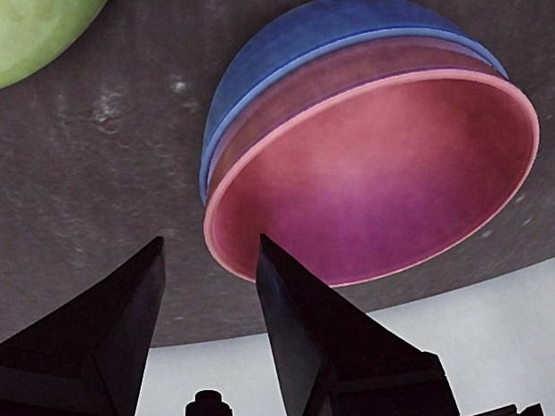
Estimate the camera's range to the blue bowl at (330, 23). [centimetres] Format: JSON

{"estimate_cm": 12.8}

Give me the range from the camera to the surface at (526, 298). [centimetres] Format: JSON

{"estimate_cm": 61.7}

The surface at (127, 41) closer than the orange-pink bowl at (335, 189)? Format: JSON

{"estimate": true}

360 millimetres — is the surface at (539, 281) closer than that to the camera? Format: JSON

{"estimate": false}

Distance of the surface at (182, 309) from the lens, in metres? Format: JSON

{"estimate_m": 0.478}

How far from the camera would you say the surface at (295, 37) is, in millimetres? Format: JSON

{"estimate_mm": 131}

